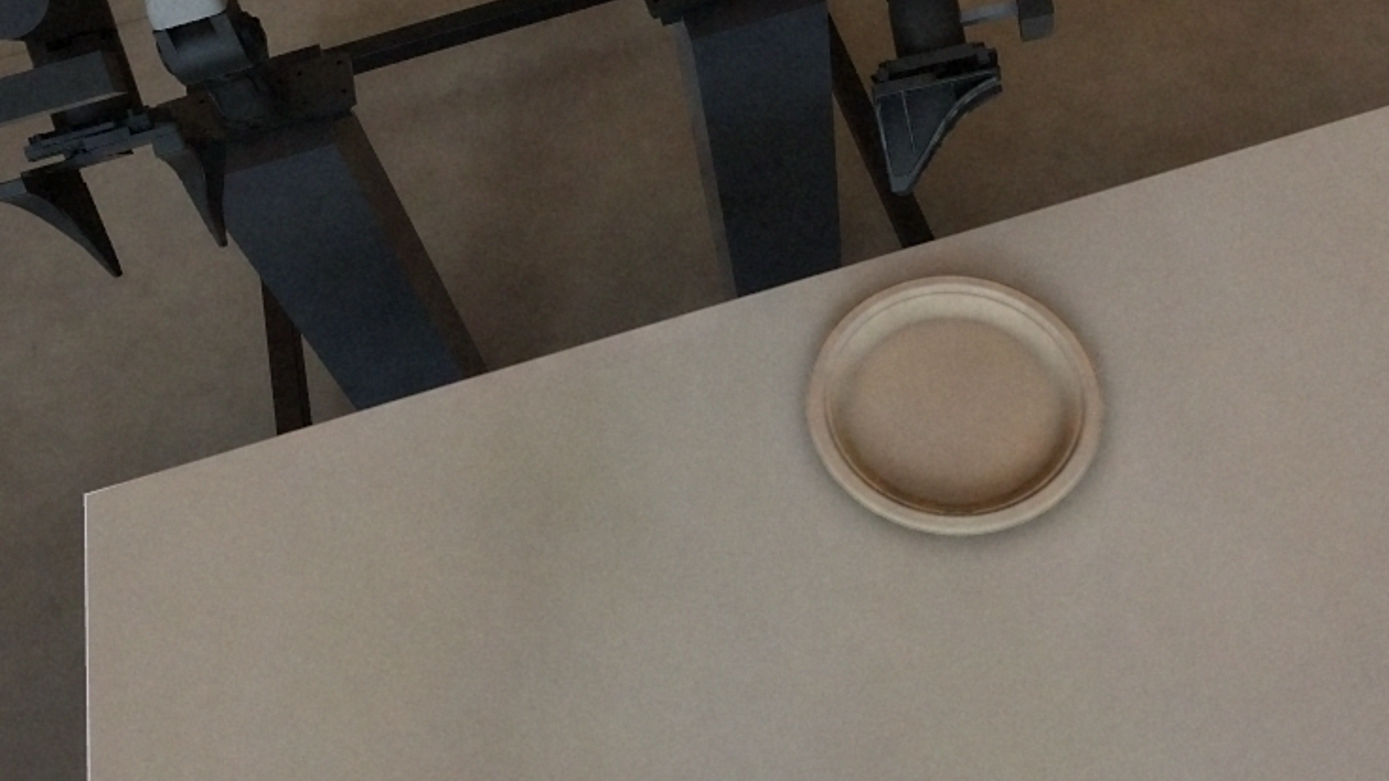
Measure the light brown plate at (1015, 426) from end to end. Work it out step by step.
Physical size: about 22.9 cm
Endpoints: (805, 404), (1104, 404)
Size in pixels = 1104 - 805 = 299 px
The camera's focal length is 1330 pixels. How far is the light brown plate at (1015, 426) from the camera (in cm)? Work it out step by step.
Depth = focal length * physical size / size in pixels = 1330 * 22.9 / 299 = 101.9 cm
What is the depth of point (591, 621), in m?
0.995
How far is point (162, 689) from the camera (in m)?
1.007
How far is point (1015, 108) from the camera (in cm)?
215.8
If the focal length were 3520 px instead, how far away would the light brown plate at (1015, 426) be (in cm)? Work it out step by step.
Depth = focal length * physical size / size in pixels = 3520 * 22.9 / 299 = 269.6 cm
